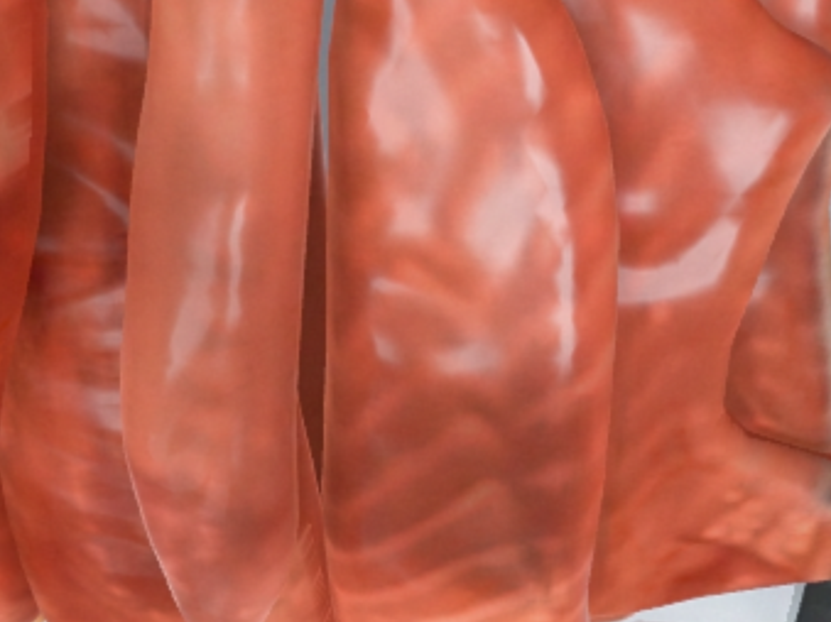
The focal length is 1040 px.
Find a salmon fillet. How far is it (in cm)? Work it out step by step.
Location: (466, 214)
Opposite edges: (326, 286), (617, 291)
Apparent size = sqrt((617 - 326)**2 + (291 - 286)**2) = 291 px
Real size ~ 4.2 cm
Distance from the camera = focal length * real size / apparent size = 1040 * 4.2 / 291 = 15.0 cm
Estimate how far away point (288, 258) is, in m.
0.134
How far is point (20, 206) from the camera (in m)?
0.132
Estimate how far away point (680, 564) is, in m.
0.205
